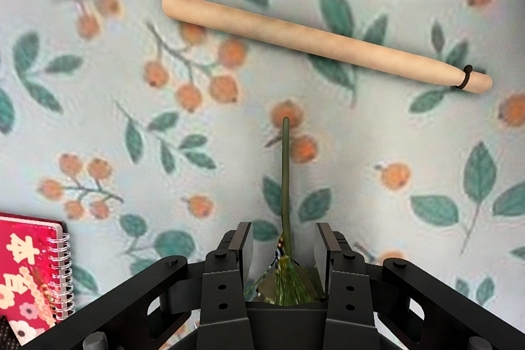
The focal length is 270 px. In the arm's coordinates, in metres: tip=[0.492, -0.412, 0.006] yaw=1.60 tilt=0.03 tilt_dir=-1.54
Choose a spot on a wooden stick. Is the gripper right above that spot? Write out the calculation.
Wooden stick: at (288, 35)
Going straight down, the gripper lands at: (285, 206)
Error right in the picture ≈ 0.002 m
Error up in the picture ≈ 0.122 m
Picture right, in the arm's axes = (cos(yaw), sin(yaw)) = (cos(1.60), sin(1.60)) = (-0.029, 1.000)
Picture up, in the arm's axes = (-sin(yaw), cos(yaw)) = (-1.000, -0.029)
Move = error right * picture right + error up * picture up = 0.002 * (-0.029, 1.000) + 0.122 * (-1.000, -0.029) = (-0.122, -0.002) m
New position = tip + move = (0.492, -0.412) + (-0.122, -0.002) = (0.370, -0.414) m
Length of the move = sqrt((-0.122)^2 + (-0.002)^2) = 0.122 m
Lined up (within 0.02 m)? 0.122 >= 0.02, so no
